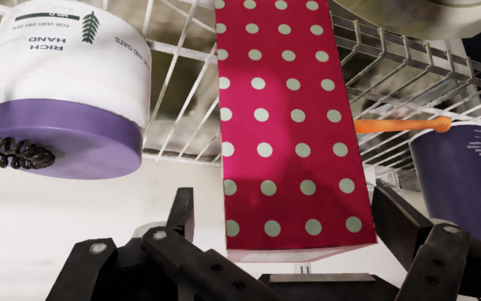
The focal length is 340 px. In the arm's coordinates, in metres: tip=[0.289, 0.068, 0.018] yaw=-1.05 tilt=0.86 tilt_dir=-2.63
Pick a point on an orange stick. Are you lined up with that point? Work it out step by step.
Orange stick: at (399, 126)
Going straight down, the gripper lands at: (270, 19)
Offset right in the image ≈ 0.156 m
Offset up in the image ≈ -0.142 m
Image right, in the arm's axes = (cos(yaw), sin(yaw)) = (cos(-1.05), sin(-1.05)) = (0.498, -0.867)
Image up, in the arm's axes = (-sin(yaw), cos(yaw)) = (0.867, 0.498)
Move = offset right · image right + offset up · image up = 0.156 · (0.498, -0.867) + (-0.142) · (0.867, 0.498) = (-0.045, -0.206) m
Target = tip + move = (0.289, 0.068) + (-0.045, -0.206) = (0.244, -0.138) m
Distance to move = √((-0.045)² + (-0.206)²) = 0.211 m
Lined up (within 0.02 m)? 0.211 ≥ 0.02, so no
